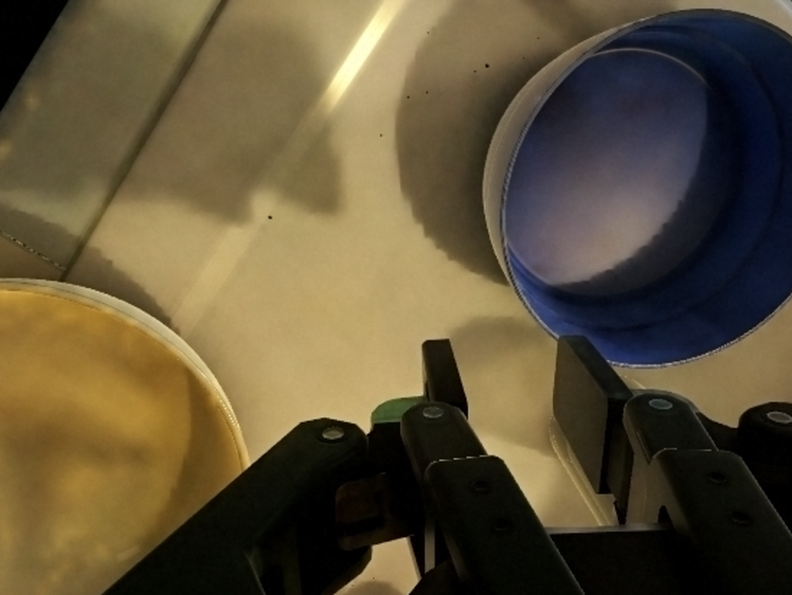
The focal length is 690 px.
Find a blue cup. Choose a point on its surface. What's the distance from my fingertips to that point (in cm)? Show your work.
Where the fingertips would meet: at (501, 372), depth ≈ 17.1 cm
Blue cup: at (710, 146), depth ≈ 24.9 cm
Ahead = object depth - fingertip depth = 24.9 - 17.1 = 7.8 cm
Right of the fingertips ≈ 9.0 cm
Down from the fingertips ≈ -7.9 cm
Distance = √(ahead² + right² + down²) = √(7.8² + 9.0² + (-7.9)²) = 14.3 cm
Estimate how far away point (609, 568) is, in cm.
9.0
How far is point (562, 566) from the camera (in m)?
0.080
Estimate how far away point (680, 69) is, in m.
0.239
